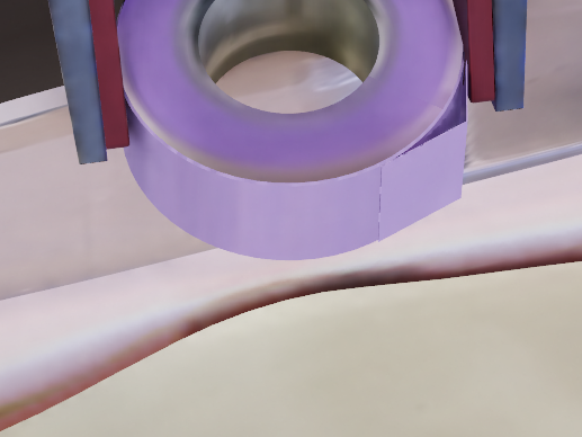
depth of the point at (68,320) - 484 mm
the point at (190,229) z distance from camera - 346 mm
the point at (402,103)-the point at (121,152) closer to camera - The point at (402,103)
